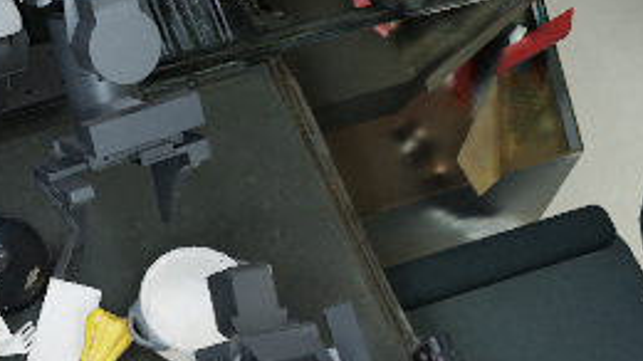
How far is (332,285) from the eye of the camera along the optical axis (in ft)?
5.566

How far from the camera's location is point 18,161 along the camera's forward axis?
1.698m

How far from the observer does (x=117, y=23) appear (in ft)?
3.878

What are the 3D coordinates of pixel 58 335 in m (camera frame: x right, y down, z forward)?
(-0.266, 0.156, 1.600)

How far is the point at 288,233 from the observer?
67.64 inches

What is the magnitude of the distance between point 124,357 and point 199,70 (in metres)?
0.365

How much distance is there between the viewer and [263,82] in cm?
181.1

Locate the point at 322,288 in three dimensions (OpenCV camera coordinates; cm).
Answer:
(0.1, 11.3, 169.3)

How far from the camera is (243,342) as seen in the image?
1.273 meters

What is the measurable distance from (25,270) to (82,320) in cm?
7.8

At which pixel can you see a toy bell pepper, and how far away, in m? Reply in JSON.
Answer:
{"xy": [110, 330], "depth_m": 1.568}

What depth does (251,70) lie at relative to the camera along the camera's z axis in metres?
1.816

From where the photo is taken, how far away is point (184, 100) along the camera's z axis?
3.969 feet

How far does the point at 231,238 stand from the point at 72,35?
52.4cm
